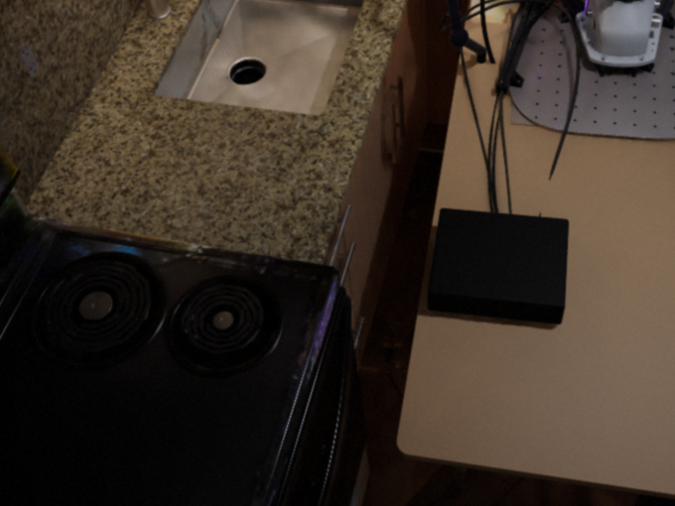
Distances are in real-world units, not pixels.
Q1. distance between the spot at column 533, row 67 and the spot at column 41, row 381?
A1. ~4.0 feet

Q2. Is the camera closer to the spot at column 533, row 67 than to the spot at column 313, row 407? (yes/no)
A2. no

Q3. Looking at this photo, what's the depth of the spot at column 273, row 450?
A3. 4.5 feet or so.

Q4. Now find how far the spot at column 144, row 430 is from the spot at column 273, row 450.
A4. 0.7 feet

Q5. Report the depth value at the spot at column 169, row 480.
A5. Somewhere near 4.4 feet.

